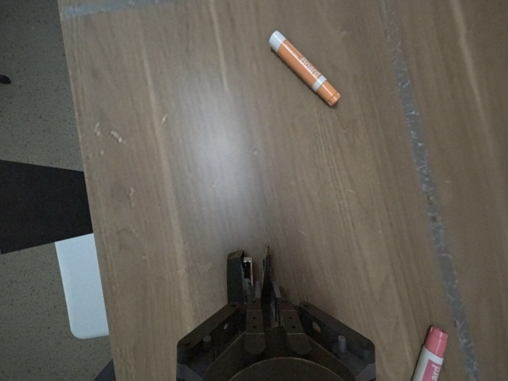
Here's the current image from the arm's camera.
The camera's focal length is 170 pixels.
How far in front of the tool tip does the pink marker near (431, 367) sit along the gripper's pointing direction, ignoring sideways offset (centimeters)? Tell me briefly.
Something like 2.5 cm.
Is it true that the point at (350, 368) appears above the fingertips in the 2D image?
No.
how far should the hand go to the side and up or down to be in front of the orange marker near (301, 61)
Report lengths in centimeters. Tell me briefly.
The offset is 4.8 cm right and 28.4 cm up.
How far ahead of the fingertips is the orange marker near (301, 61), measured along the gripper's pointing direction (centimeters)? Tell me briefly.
It's 1.3 cm.
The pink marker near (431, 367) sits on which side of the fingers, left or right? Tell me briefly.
It's right for the pink marker near (431, 367).
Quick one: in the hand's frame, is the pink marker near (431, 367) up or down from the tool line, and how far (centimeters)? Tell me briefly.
Just 10.2 cm down.
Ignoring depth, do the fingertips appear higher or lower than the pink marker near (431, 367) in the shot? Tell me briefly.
The fingertips are higher in the shot.
